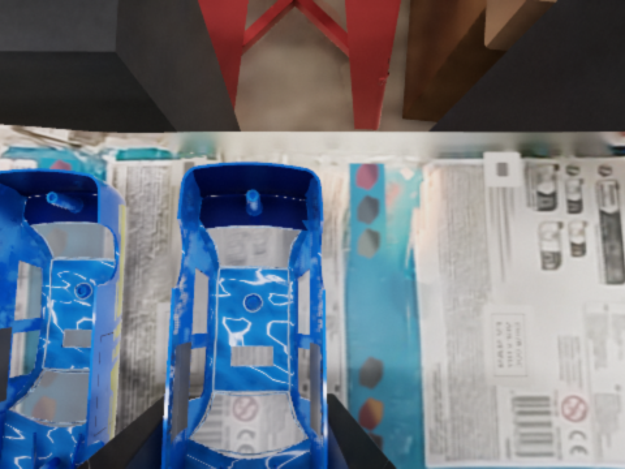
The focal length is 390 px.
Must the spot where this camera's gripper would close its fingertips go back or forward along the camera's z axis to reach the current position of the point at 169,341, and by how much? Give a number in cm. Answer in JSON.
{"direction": "back", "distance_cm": 1.9}

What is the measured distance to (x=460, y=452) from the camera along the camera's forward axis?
17.0cm

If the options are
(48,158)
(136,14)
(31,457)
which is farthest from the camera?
(136,14)

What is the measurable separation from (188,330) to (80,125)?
0.699 feet

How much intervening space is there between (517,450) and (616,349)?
0.060 meters

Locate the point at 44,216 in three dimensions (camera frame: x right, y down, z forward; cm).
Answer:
(-11.2, -0.7, 15.4)

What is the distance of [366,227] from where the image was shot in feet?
0.581

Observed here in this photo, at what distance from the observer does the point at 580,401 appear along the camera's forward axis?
0.579 ft

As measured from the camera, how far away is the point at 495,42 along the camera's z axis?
1.540 ft

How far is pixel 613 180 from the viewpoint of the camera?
186 mm

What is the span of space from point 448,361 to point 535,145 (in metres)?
0.106

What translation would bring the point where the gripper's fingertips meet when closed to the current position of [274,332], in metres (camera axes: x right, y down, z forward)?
(0.004, -0.018, 0.021)

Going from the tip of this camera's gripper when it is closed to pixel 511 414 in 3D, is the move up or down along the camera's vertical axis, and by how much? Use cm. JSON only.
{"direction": "down", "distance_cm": 2.0}

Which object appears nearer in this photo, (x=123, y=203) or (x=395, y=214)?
(x=123, y=203)

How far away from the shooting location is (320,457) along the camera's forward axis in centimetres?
12.3

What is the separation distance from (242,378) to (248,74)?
91.0 cm

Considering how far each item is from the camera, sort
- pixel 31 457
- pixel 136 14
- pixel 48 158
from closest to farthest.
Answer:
pixel 31 457 → pixel 48 158 → pixel 136 14

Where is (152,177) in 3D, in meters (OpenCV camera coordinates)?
(-0.074, -0.026, 0.174)

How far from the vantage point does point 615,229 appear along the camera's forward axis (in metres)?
0.184

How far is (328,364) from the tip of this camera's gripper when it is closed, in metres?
0.046

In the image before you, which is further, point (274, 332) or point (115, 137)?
point (115, 137)

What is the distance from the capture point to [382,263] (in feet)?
0.576

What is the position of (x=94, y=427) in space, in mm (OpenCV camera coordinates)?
(-75, 66, 128)

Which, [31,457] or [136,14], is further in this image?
[136,14]

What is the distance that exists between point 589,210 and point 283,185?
0.140m

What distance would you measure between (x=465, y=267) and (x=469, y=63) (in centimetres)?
63.5

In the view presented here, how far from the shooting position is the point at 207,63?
389 millimetres
